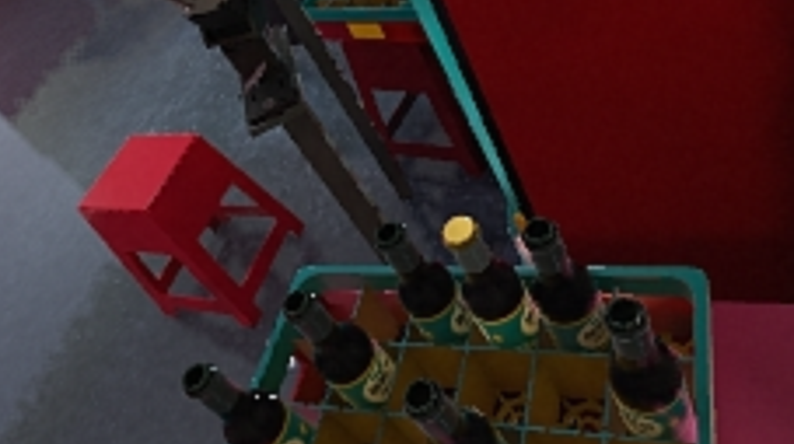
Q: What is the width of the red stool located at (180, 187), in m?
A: About 0.50 m
